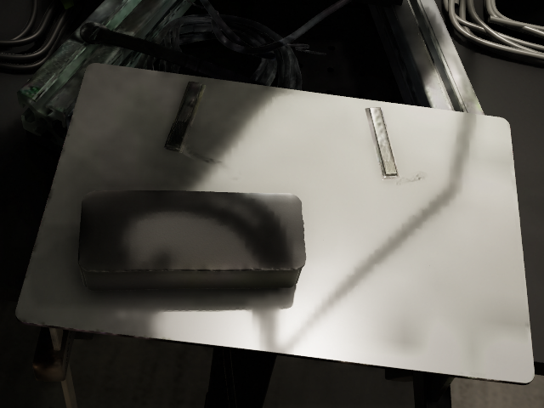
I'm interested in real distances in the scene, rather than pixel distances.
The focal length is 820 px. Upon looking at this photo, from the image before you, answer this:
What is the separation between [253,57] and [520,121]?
0.734ft

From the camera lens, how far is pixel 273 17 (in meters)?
0.693

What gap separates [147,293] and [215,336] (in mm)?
48

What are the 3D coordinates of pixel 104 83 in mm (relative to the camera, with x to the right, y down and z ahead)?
(-115, -83, 564)

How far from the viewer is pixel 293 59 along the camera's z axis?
64.1 centimetres

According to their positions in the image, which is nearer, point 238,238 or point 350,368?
point 238,238

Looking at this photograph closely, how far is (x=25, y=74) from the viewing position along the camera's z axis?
639mm

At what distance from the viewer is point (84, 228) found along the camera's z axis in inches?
18.34

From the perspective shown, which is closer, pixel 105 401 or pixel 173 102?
pixel 173 102

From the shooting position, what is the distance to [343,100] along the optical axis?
57.8 cm

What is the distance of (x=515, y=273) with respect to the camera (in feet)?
1.684

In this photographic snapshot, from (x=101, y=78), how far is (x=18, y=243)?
126 millimetres

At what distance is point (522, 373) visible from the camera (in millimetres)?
476

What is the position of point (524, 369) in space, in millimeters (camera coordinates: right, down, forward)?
(147, 96, 477)

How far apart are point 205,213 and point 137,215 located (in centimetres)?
3.9

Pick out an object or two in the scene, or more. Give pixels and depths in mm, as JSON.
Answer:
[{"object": "white cable coil", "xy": [519, 49], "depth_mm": 704}, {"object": "grey rectangular block", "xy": [216, 253], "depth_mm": 465}, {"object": "dark grey cable coil", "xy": [225, 26], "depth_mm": 629}, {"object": "small white board", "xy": [386, 284], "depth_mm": 499}]

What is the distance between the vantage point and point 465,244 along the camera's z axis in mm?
521

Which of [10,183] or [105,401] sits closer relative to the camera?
[10,183]
